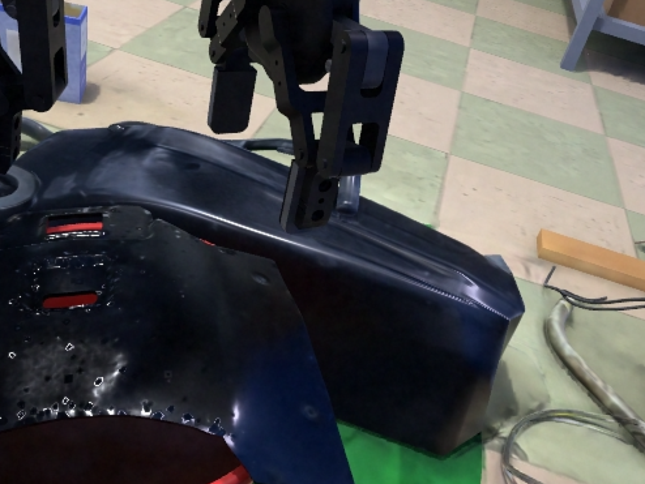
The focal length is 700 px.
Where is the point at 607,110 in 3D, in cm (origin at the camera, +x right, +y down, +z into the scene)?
(61.3, -28.3, 148.5)

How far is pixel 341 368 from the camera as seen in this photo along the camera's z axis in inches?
24.76

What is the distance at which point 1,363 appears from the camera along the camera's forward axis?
13.28 inches

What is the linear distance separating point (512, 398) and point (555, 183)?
0.530 metres

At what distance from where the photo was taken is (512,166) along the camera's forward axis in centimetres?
115.6

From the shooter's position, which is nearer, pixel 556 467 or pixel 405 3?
pixel 556 467

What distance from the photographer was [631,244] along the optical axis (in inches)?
40.59

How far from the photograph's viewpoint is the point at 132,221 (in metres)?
0.434

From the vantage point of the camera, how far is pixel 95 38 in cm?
119.6

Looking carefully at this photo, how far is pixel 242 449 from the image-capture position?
33.8 centimetres

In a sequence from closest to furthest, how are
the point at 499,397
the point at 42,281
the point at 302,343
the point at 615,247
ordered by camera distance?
the point at 42,281 → the point at 302,343 → the point at 499,397 → the point at 615,247

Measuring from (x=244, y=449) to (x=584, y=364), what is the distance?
1.718 ft

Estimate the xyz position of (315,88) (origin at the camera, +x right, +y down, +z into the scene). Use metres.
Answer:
(-0.013, -0.274, 1.234)

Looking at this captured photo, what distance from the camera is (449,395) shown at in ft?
2.013

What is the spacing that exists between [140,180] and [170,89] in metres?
0.484

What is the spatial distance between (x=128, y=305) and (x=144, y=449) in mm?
117

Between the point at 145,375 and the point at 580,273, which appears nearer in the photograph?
the point at 145,375
